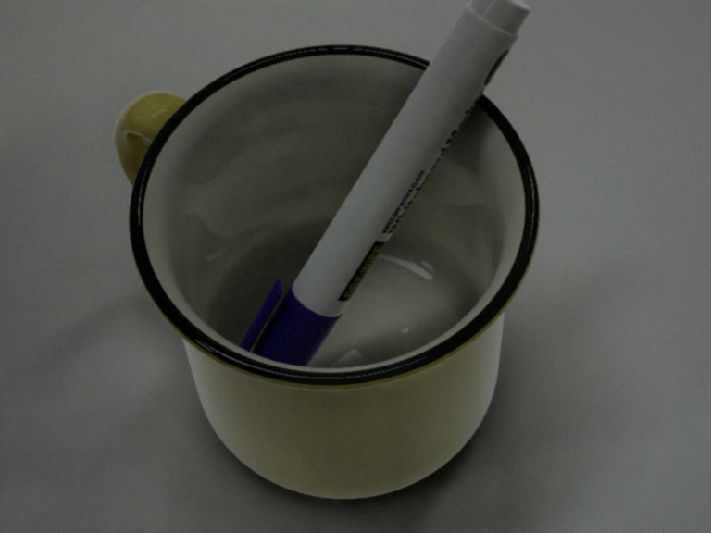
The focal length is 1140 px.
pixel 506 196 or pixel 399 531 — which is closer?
pixel 506 196

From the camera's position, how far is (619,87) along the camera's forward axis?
39.4cm

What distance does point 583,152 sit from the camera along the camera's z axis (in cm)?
38.0

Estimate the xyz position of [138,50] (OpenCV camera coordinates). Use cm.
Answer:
(-7.8, -7.8, 41.0)

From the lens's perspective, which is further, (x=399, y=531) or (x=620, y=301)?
(x=620, y=301)

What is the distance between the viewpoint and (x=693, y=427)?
327 mm

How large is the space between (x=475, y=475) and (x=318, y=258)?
8.0cm

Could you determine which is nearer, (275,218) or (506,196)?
(506,196)

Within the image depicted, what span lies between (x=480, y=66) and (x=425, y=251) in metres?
0.090

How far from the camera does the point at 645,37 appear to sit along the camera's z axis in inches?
15.97

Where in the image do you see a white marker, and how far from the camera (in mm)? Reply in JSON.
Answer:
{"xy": [436, 96], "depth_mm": 270}

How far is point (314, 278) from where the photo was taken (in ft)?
0.962

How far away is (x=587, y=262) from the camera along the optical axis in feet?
1.172

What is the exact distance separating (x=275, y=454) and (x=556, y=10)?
0.208 metres

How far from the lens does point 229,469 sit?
1.065 ft

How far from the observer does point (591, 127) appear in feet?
1.264

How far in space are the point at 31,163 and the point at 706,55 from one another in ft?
0.779

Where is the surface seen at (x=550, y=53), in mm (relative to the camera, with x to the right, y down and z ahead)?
(69, -76, 403)
